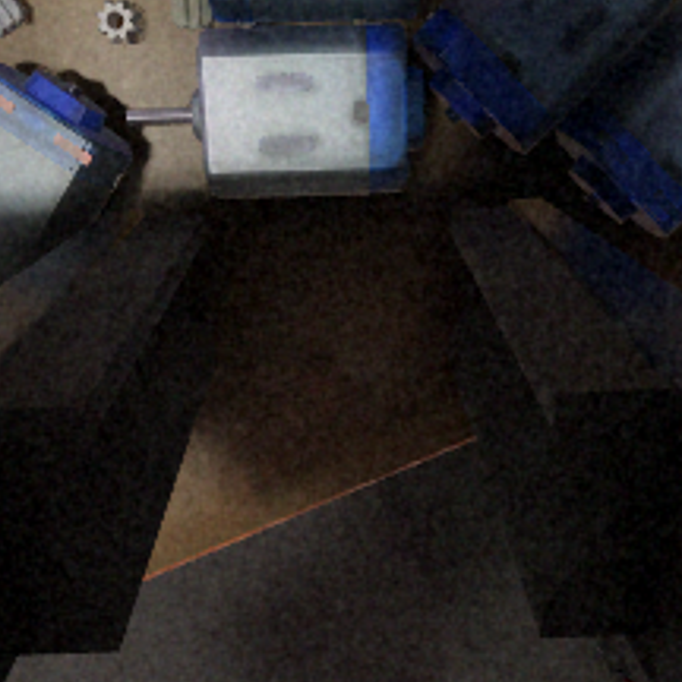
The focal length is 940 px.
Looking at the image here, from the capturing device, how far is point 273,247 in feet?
0.418

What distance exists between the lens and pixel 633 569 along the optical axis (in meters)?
0.064

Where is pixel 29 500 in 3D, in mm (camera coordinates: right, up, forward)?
(-21, -11, 62)

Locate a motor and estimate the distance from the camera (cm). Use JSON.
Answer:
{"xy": [254, 127], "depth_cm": 10.9}

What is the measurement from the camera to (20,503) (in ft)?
0.205

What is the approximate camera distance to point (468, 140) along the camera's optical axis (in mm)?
124

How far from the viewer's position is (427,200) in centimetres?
12.6

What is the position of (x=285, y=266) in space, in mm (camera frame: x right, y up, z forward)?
(-7, 10, 128)

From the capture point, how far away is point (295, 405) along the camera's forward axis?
13.3 cm

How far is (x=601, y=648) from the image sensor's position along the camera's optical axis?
914mm

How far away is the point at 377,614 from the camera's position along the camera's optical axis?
0.963 metres
